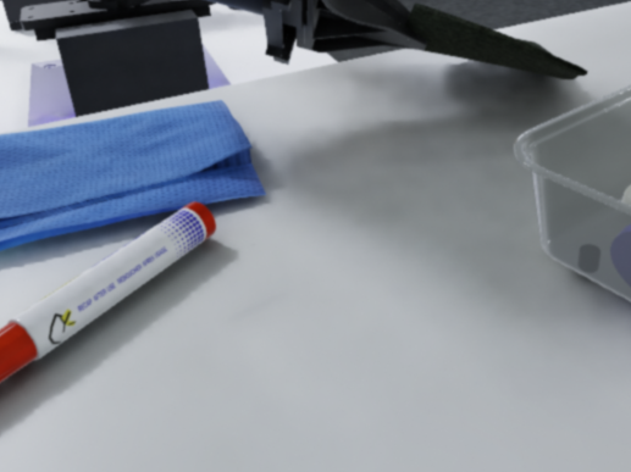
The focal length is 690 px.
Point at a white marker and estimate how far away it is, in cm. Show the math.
Position in the image: (99, 284)
Endpoints: (29, 336), (207, 208)
Apparent span = √((207 - 29)² + (336 - 208)²) = 219 px
True span ≈ 9.7 cm
Distance = focal length × true span / apparent span = 690 × 9.7 / 219 = 30.6 cm
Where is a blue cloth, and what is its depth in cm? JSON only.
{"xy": [50, 193], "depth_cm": 37.8}
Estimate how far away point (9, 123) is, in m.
0.857
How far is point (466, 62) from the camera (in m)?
0.559
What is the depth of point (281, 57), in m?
0.450
